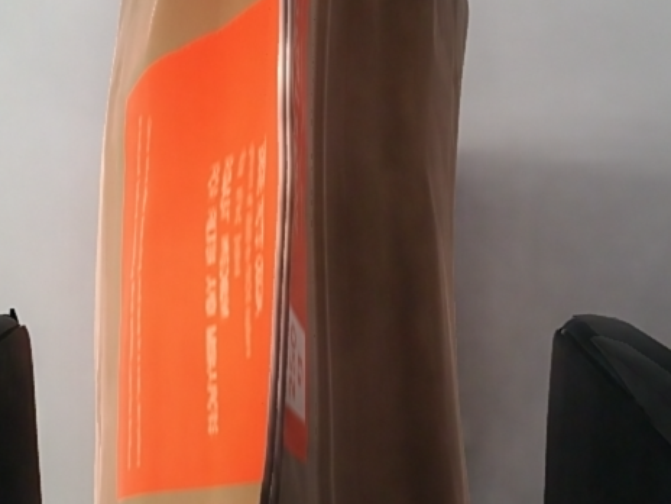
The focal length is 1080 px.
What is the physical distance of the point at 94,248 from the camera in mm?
265

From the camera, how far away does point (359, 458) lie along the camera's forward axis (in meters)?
0.122

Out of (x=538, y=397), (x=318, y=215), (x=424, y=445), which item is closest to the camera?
(x=318, y=215)

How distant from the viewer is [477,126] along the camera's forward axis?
27.4 cm

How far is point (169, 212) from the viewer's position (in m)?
0.142

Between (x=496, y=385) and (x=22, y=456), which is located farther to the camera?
(x=496, y=385)

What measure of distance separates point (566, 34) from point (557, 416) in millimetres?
207

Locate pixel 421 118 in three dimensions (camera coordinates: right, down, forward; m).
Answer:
(0.012, -0.019, 0.152)

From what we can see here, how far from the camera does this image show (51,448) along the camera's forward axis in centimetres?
25.0

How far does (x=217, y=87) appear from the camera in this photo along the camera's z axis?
142mm

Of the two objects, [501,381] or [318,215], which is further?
[501,381]

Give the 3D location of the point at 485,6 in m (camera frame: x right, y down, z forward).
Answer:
(0.039, -0.065, 0.284)

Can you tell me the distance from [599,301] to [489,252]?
2.9 centimetres

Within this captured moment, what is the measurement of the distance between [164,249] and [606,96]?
0.551ft

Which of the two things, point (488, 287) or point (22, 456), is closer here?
point (22, 456)

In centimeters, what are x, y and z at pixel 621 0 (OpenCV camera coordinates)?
(7.5, -6.6, 28.5)

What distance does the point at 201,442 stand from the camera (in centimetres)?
13.1

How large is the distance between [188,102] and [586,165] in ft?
0.494

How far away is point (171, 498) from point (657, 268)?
16.5 centimetres

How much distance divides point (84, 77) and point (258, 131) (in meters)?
0.159

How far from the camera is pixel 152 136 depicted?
0.490 feet

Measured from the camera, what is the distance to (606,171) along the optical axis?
270 millimetres

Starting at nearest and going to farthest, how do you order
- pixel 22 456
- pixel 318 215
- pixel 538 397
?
pixel 22 456 → pixel 318 215 → pixel 538 397
